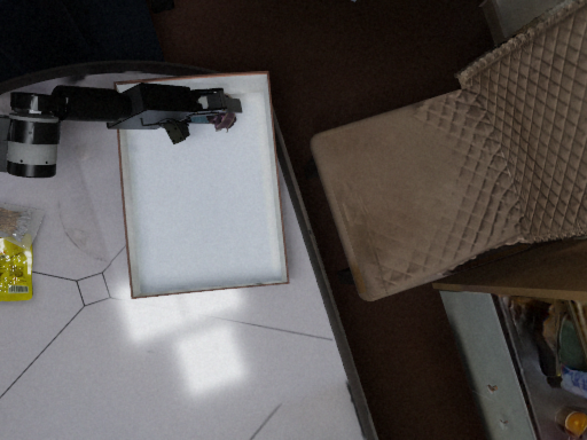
> distance from camera to the cotton swab pack at (22,227)? Use a full sentence.
The depth of the cotton swab pack at (22,227) is 1.139 m.
> From this vantage point, how far off is pixel (292,274)? Use a full sentence.
Looking through the camera, pixel (292,274) is about 1.208 m away.
> So how far away from us is pixel (347,438) in this picture? Use a full sentence.
The distance between the lens and pixel (347,438) is 1.197 m.
> Pixel (180,257) — depth? Use a full sentence.
From the viewpoint of this photo, pixel (180,257) is 1.187 m away.
